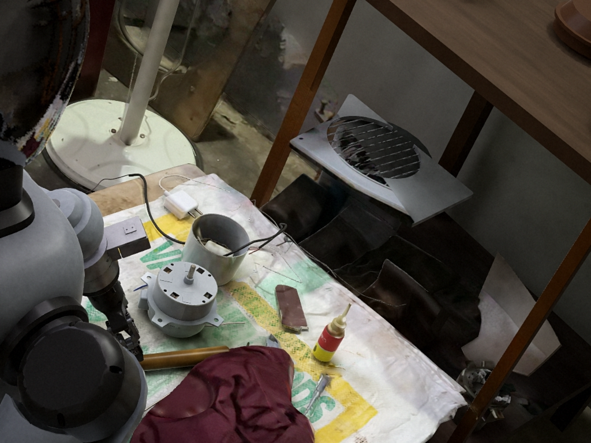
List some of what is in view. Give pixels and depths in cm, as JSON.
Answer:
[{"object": "grey motor", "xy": [191, 300], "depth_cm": 161.5}, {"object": "fan grille", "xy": [386, 175], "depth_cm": 205.5}, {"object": "white charger plug", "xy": [180, 202], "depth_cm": 188.1}]

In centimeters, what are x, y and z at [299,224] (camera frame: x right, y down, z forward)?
(0.9, 0.7, 214.5)

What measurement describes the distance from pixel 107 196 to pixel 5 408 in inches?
39.57

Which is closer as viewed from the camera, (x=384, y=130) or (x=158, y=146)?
(x=384, y=130)

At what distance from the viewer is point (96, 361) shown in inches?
35.43

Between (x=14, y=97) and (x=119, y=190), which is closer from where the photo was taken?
(x=14, y=97)

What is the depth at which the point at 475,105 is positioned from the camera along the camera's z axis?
2.25 m

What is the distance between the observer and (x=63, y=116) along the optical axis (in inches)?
98.55

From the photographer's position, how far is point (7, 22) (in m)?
0.80

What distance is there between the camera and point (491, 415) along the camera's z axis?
6.139 feet

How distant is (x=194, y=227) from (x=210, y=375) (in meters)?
0.32

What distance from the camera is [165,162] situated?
8.174ft

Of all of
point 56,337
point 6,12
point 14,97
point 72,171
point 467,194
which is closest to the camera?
point 6,12

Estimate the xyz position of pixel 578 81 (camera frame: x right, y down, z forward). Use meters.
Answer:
(0.490, -0.243, 1.735)

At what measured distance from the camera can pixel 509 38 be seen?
1781 mm

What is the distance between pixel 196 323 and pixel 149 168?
2.928 feet

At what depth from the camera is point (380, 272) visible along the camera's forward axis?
197.9 centimetres

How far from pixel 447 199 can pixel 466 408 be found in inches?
16.68
